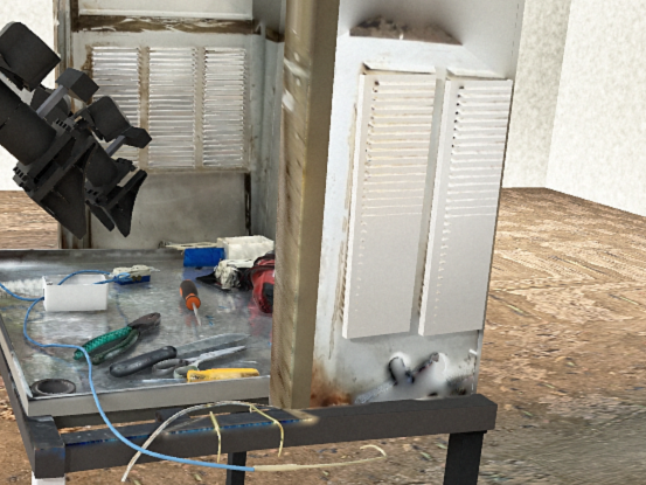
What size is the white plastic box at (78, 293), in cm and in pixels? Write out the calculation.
True size ≈ 10.6 cm
Edge pixels: (43, 293), (108, 293)
Size in the image = 108 - 43 = 65 px
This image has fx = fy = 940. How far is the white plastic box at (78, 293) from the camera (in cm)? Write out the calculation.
Distance = focal length * true size / size in the image = 940 * 10.6 / 65 = 153.3 cm
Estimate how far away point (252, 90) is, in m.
1.958
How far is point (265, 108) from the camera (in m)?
1.972
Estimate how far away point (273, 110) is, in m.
1.964
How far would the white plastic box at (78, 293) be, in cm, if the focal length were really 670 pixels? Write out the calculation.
Distance = focal length * true size / size in the image = 670 * 10.6 / 65 = 109.3 cm
